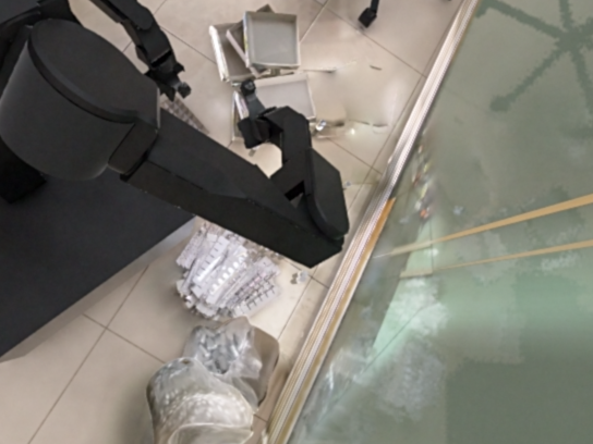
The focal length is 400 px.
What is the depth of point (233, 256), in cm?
104.1
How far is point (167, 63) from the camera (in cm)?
96.7
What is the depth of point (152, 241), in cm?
82.3
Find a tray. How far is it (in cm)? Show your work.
Position in the image: (267, 51)
Edge pixels: (271, 13), (271, 68)
Size in the image = 68 − 13 = 55 px
Real size ≈ 15.4 cm
Distance = focal length × real size / size in the image = 400 × 15.4 / 55 = 112.0 cm
